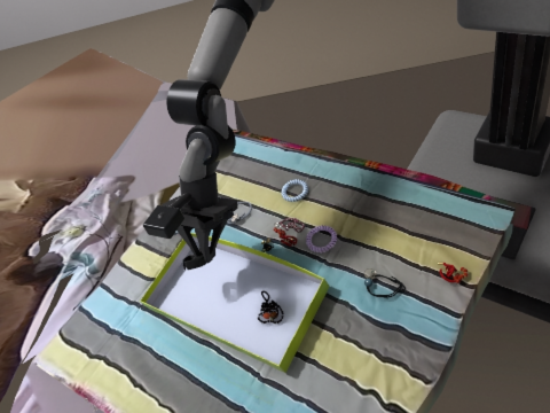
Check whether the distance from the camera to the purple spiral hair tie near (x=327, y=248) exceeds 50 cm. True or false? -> true
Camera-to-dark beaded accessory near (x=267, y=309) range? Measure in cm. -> Approximately 74 cm.
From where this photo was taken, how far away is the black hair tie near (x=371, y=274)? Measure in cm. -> 73 cm, roughly.
